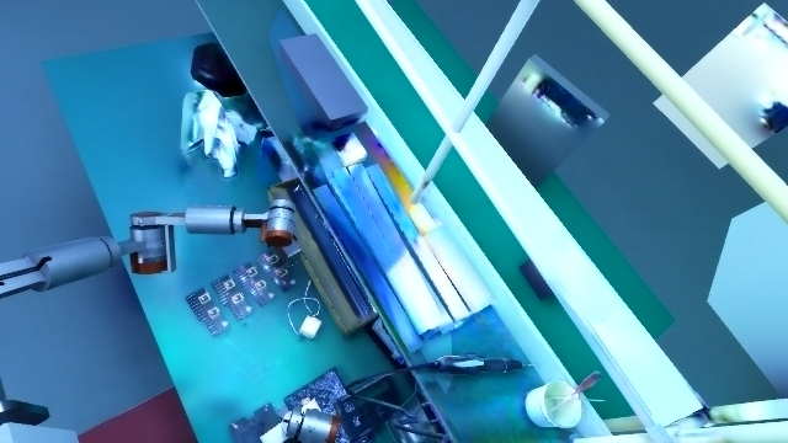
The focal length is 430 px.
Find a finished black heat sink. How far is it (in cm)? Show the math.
Location: (217, 326)
Edge pixels: (194, 292), (221, 333)
Span in the image = √((221 - 194)² + (333 - 292)²) = 49 px
Real span ≈ 15.3 cm
Depth = focal length × real span / span in the image = 430 × 15.3 / 49 = 134.3 cm
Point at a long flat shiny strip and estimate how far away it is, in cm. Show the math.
Location: (410, 271)
Edge pixels: (355, 164), (437, 325)
Span in the image = √((437 - 355)² + (325 - 164)²) = 181 px
Real span ≈ 53.4 cm
Depth = focal length × real span / span in the image = 430 × 53.4 / 181 = 126.9 cm
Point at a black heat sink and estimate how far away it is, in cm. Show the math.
Location: (272, 261)
Edge pixels: (263, 253), (289, 290)
Span in the image = √((289 - 263)² + (290 - 253)²) = 45 px
Real span ≈ 15.4 cm
Depth = focal length × real span / span in the image = 430 × 15.4 / 45 = 147.2 cm
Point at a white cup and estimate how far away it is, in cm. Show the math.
Location: (537, 405)
Edge pixels: (524, 404), (580, 404)
Span in the image = 580 - 524 = 56 px
Real span ≈ 13.4 cm
Depth = focal length × real span / span in the image = 430 × 13.4 / 56 = 102.9 cm
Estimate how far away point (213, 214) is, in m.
1.028
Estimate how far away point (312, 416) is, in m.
0.921
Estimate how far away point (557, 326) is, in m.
1.248
